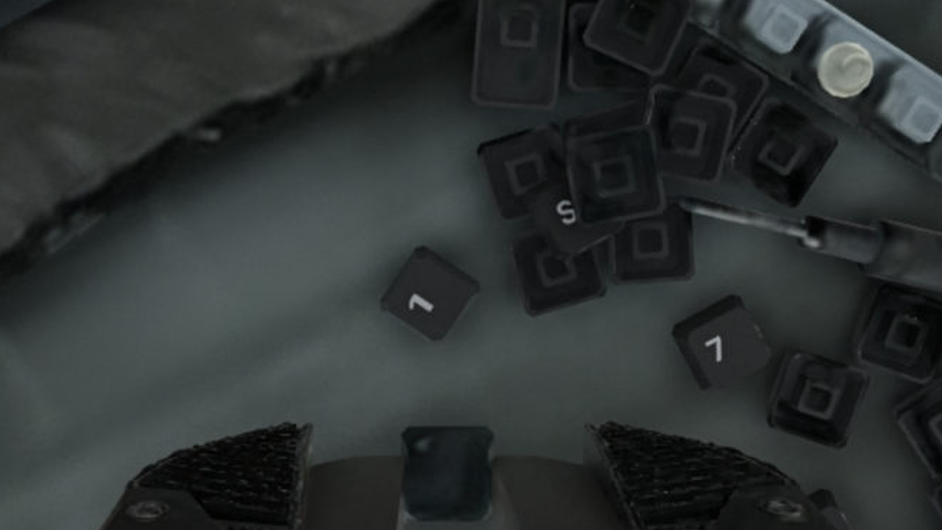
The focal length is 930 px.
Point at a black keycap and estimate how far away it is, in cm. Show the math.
Location: (725, 341)
Opposite edges: (702, 309), (740, 379)
Span in pixels = √((740 - 702)² + (379 - 309)²) = 80 px
Actual span ≈ 1.6 cm
Distance = focal length × actual span / span in pixels = 930 × 1.6 / 80 = 18.6 cm
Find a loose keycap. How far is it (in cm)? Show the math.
Location: (458, 480)
Opposite edges: (447, 427), (447, 521)
Span in pixels = 521 - 427 = 94 px
Actual span ≈ 1.7 cm
Distance = focal length × actual span / span in pixels = 930 × 1.7 / 94 = 16.8 cm
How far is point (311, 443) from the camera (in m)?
0.161
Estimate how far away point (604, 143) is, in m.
0.181
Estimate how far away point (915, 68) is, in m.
0.188
